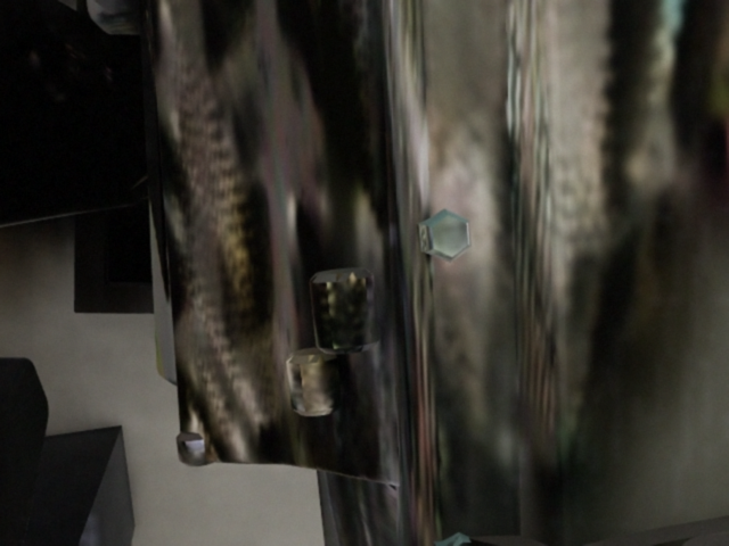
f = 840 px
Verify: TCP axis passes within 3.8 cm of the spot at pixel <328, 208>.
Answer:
no
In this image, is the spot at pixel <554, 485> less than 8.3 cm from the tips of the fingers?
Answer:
no
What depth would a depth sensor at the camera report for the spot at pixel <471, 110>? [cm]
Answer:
The spot at pixel <471, 110> sits about 19.9 cm away.
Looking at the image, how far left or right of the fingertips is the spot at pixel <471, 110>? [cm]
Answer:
For the spot at pixel <471, 110>: 2.2 cm right.
